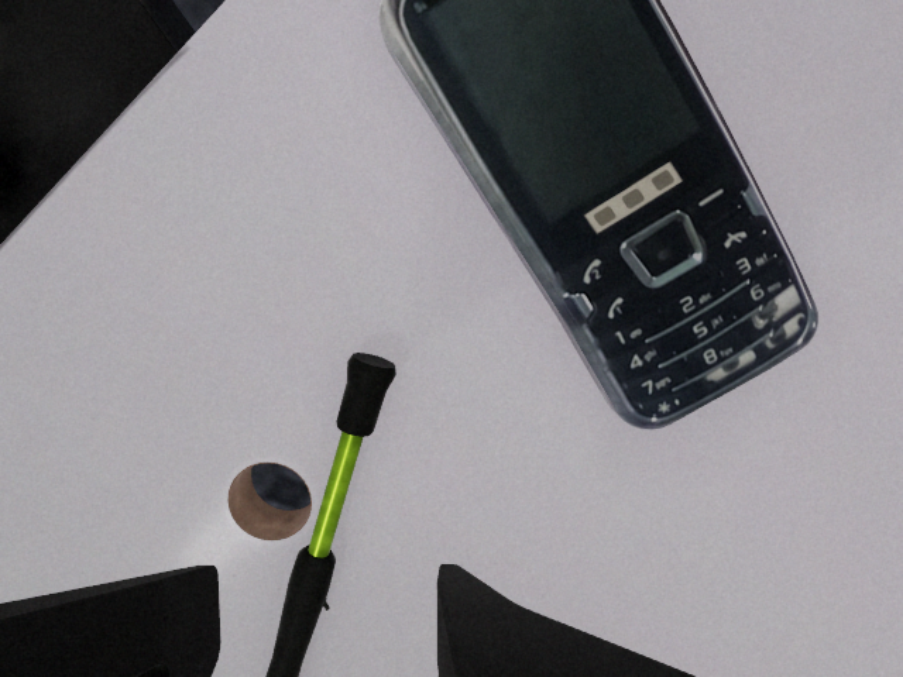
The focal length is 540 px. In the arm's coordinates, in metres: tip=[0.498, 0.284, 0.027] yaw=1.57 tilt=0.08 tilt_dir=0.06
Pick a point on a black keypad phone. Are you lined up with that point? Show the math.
Black keypad phone: at (589, 168)
Where the gripper would land: (382, 449)
Error right in the picture: about 0.049 m
Error up in the picture: about 0.071 m
Picture right, in the arm's axes = (cos(yaw), sin(yaw)) = (cos(1.57), sin(1.57)) = (0.001, 1.000)
Picture up, in the arm's axes = (-sin(yaw), cos(yaw)) = (-1.000, 0.001)
Move = error right * picture right + error up * picture up = 0.049 * (0.001, 1.000) + 0.071 * (-1.000, 0.001) = (-0.071, 0.049) m
New position = tip + move = (0.498, 0.284) + (-0.071, 0.049) = (0.427, 0.333) m
Distance to move = sqrt((-0.071)^2 + 0.049^2) = 0.086 m
Lined up (within 0.02 m)? 0.086 >= 0.02, so no
